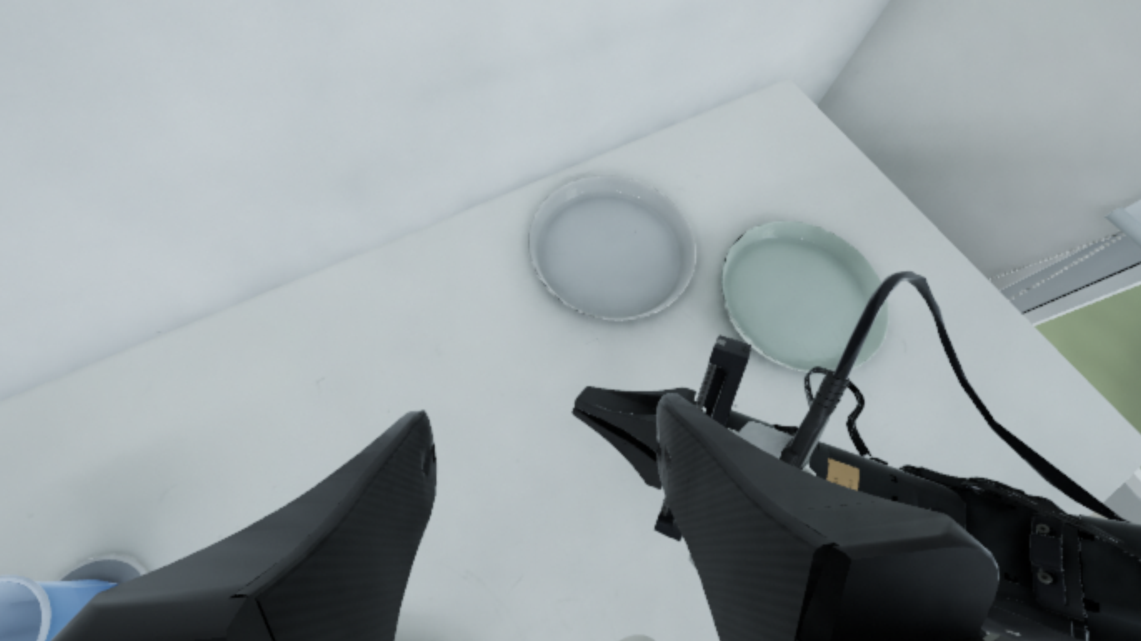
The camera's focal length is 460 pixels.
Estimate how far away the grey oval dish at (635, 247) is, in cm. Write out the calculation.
Real span: about 18.7 cm
Edges: (528, 247), (696, 247)
Span in pixels = 696 - 528 = 168 px
Depth = focal length * real span / span in pixels = 460 * 18.7 / 168 = 51.2 cm
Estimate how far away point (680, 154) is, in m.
0.584
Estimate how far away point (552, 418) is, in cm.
44.3
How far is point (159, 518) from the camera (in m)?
0.386
